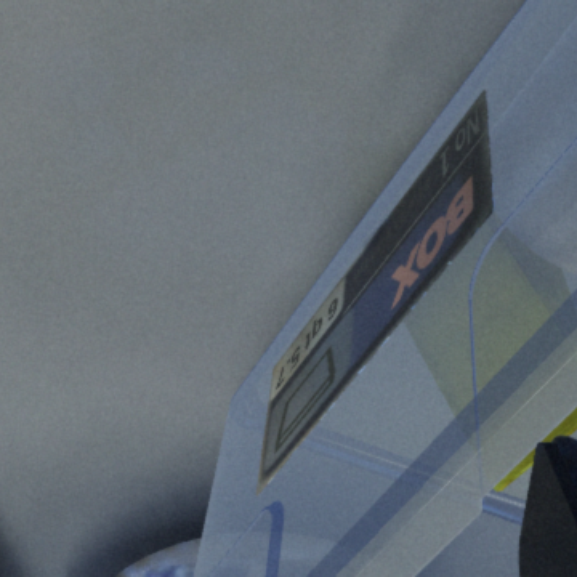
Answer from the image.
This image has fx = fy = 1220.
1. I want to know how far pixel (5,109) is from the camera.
25 centimeters
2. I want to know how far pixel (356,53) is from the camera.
24 centimeters
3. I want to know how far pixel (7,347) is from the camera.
30 centimeters
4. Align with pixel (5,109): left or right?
left
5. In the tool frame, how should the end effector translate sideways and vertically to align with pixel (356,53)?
right by 3 centimeters; down by 2 centimeters
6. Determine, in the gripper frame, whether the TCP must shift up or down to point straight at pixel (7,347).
down
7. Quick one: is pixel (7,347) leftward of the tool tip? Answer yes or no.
yes
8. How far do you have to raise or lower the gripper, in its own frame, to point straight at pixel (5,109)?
down by 3 centimeters
